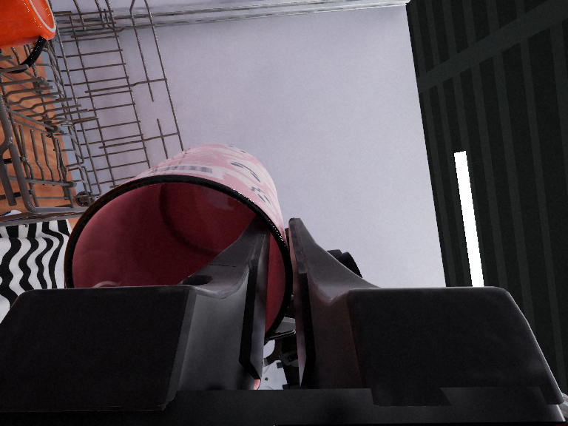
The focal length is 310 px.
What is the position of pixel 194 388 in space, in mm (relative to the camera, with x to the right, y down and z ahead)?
(-11, 21, 37)

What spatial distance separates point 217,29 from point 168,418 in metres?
0.913

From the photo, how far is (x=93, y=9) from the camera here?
70.6 cm

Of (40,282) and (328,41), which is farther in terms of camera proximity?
(328,41)

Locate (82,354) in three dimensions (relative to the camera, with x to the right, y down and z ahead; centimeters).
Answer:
(-2.0, 1.4, 3.1)

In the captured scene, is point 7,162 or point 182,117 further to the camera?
point 182,117

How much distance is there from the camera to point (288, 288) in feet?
0.406

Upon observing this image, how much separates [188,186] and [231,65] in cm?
68.7

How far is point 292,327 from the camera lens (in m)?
0.231

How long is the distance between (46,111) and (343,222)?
699mm

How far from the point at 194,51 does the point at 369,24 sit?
490 millimetres

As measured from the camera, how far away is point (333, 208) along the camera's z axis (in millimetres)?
877

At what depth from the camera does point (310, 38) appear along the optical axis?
2.740ft

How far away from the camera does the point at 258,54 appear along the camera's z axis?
80.9 centimetres

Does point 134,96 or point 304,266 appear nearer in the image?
point 304,266

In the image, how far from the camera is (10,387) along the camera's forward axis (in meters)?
0.029

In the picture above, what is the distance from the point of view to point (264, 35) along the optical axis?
0.810m
